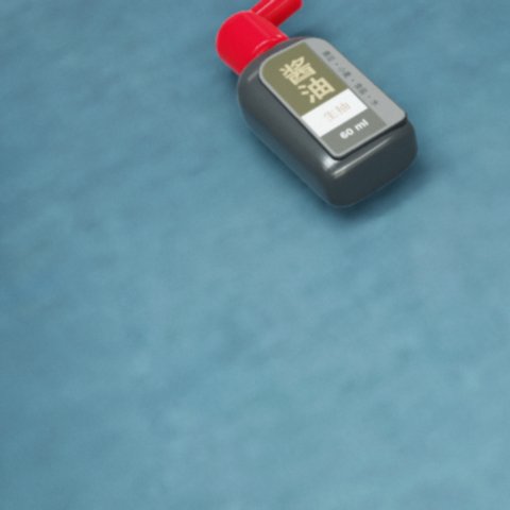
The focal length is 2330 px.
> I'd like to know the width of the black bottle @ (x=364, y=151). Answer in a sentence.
The estimated width of the black bottle @ (x=364, y=151) is 5.0 cm.
